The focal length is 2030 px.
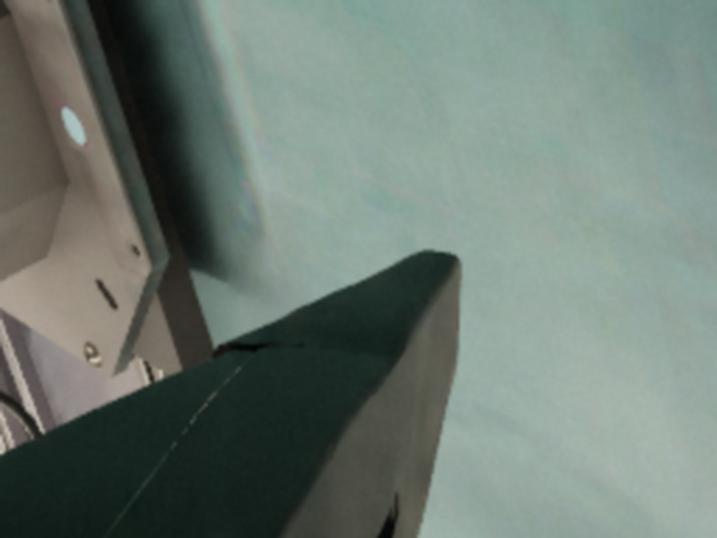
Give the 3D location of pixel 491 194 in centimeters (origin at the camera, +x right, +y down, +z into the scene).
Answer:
(3.1, -1.7, 47.1)

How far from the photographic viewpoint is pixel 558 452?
503 millimetres

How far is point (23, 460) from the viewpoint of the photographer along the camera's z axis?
0.367ft

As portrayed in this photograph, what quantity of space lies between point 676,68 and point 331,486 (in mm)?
290

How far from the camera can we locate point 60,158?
0.578 meters

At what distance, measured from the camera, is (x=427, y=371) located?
15.2cm

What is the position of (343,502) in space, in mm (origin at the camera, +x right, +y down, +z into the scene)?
(-1, 14, 118)

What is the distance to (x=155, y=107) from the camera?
0.601 m

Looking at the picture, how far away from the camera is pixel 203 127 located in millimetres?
581

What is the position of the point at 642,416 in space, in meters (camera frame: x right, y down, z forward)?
(0.065, 0.034, 0.463)

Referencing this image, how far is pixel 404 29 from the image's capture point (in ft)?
1.533

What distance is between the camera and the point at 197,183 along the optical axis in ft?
1.977

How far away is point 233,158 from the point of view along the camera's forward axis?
574 mm

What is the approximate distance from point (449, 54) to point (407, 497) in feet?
1.039
